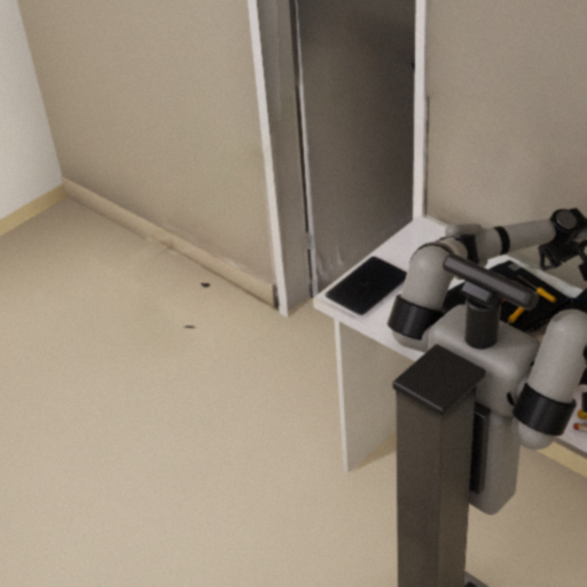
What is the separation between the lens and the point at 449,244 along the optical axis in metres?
2.07

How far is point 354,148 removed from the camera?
129.59 inches

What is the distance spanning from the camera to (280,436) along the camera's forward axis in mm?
3351

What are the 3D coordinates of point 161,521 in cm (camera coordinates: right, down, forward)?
(-39.8, 68.4, 312.4)

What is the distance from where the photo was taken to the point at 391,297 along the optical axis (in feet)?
8.88

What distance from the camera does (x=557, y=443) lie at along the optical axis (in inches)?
124.17

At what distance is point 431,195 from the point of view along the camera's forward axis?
2959mm

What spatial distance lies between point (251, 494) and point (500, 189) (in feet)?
3.91

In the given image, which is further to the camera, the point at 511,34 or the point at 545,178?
the point at 545,178

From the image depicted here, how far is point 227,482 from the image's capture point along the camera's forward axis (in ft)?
10.57

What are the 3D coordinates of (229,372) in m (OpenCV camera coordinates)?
(-0.220, 0.272, 3.597)

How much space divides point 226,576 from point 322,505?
0.37 m

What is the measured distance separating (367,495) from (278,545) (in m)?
0.32

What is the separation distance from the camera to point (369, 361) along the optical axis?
3.02m

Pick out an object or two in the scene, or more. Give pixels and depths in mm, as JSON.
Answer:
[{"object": "black tablet", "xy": [373, 273], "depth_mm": 2770}]

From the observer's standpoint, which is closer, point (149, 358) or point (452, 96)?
point (452, 96)

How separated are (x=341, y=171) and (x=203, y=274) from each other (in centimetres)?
86.9

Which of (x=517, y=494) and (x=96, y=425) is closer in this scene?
(x=517, y=494)
